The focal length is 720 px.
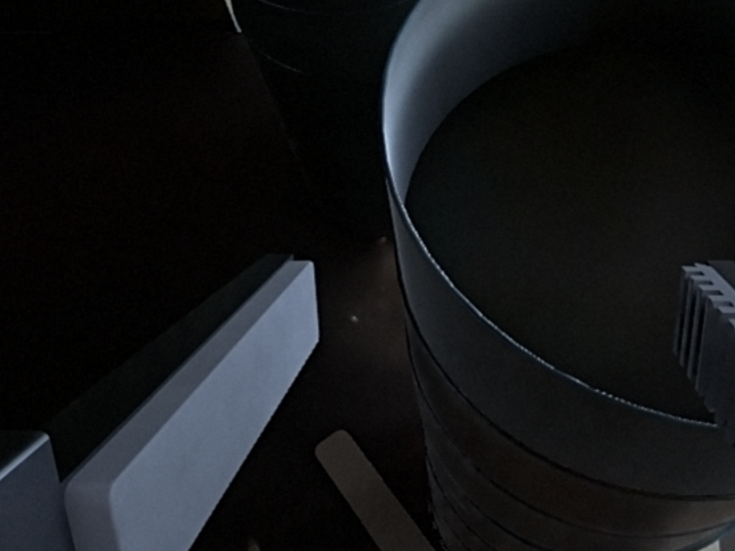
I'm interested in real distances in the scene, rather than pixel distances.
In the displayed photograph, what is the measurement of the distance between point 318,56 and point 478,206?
0.252m

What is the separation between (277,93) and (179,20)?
334mm

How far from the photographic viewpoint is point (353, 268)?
2.008 feet

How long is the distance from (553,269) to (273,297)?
123 millimetres

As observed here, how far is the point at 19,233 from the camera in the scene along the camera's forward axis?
674 mm

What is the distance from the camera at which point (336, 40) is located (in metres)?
0.411

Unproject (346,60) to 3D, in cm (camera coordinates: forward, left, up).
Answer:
(42.4, 0.9, 12.0)

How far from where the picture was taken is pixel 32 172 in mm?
703

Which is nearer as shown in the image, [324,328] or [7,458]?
[7,458]

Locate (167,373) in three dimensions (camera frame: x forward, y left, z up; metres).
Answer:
(0.064, 0.016, -0.008)

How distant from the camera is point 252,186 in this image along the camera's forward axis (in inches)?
26.17

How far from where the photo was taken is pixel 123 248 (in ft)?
2.141

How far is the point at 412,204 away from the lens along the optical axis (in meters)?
0.206

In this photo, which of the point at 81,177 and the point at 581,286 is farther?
the point at 81,177

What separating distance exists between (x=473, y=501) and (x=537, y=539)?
0.028m

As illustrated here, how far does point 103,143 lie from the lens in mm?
709

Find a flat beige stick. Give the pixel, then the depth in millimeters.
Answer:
(406,550), 496 millimeters

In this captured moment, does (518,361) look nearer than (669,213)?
Yes
